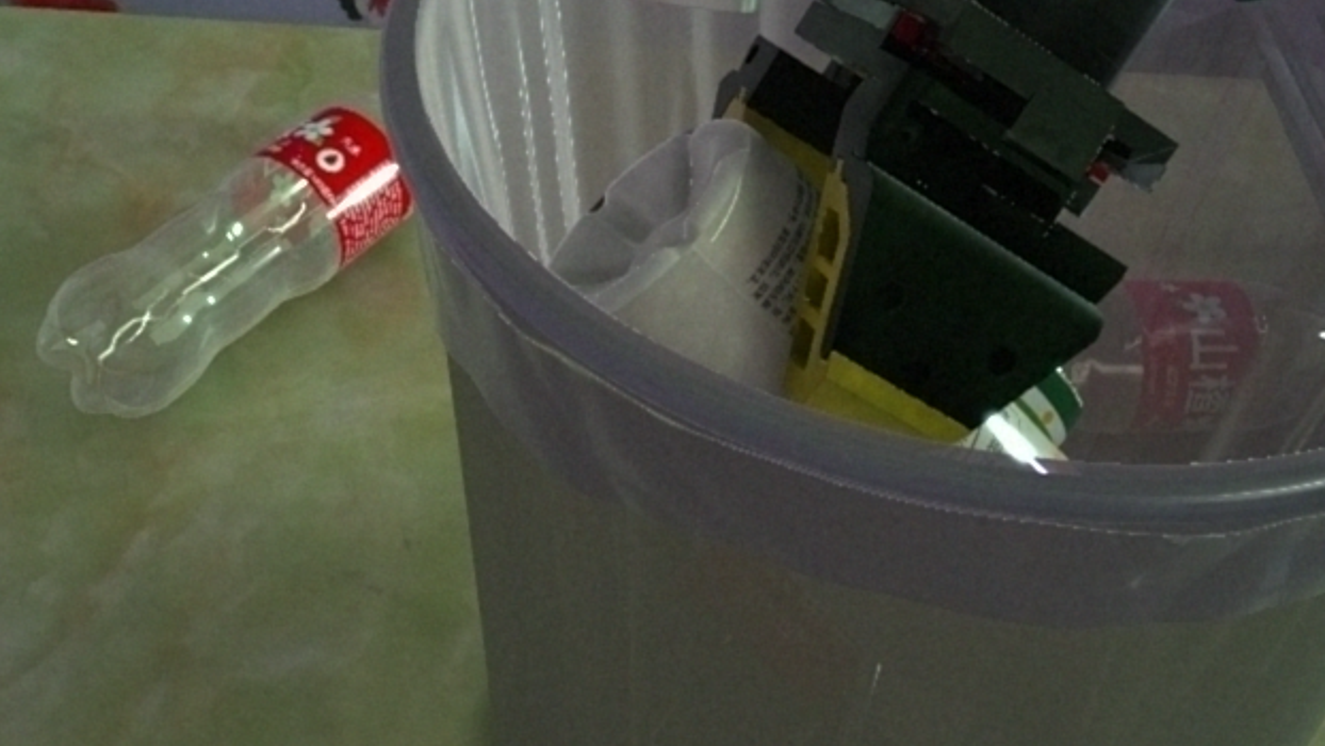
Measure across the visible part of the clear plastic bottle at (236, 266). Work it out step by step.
Physical size ≈ 5.1 cm
Opposite edges: (196, 205), (268, 313)
Size in pixels = sqrt((268 - 196)^2 + (313 - 205)^2) = 130 px
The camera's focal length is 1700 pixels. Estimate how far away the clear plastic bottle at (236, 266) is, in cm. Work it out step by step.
Distance = focal length * physical size / size in pixels = 1700 * 5.1 / 130 = 66.7 cm
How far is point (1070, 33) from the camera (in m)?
0.350
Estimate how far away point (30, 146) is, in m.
0.784
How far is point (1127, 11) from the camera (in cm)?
35.4
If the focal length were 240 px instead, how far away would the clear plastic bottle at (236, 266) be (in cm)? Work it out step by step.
Distance = focal length * physical size / size in pixels = 240 * 5.1 / 130 = 9.4 cm
